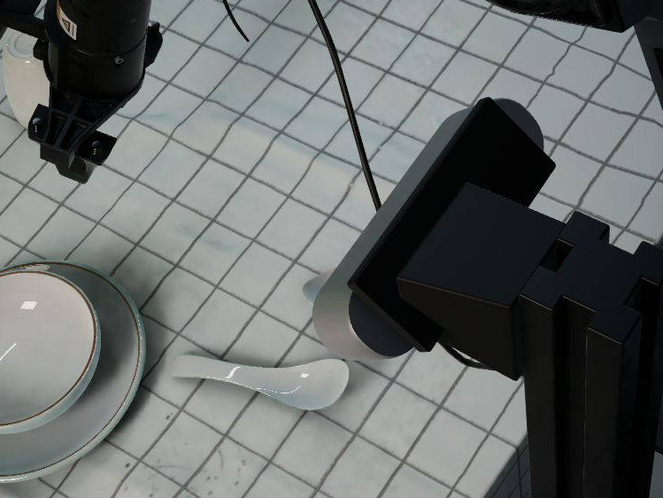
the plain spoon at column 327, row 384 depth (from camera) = 949 millimeters
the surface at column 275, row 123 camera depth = 1090 millimeters
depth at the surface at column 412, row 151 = 1057 millimeters
